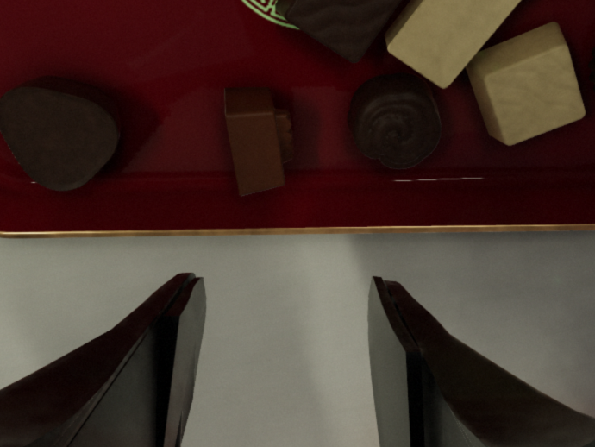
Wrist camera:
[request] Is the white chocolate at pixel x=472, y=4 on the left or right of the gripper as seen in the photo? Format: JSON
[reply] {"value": "right"}
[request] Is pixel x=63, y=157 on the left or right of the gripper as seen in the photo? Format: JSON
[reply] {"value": "left"}
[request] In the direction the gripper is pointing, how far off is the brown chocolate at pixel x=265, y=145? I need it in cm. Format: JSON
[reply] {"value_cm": 5.0}
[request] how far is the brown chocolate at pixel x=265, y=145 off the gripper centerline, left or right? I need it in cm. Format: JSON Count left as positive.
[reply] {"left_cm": 0.8}
